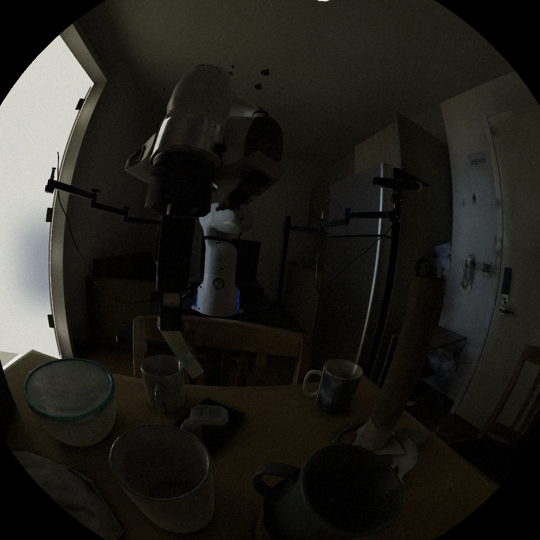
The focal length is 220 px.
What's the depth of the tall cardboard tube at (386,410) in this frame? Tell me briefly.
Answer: Estimated at 0.220 m.
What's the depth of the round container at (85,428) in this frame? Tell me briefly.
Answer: Estimated at 0.151 m.
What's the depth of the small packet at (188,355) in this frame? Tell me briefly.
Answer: Estimated at 0.199 m.
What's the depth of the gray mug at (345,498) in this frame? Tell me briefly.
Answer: Estimated at 0.117 m.
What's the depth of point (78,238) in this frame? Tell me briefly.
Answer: Estimated at 1.307 m.
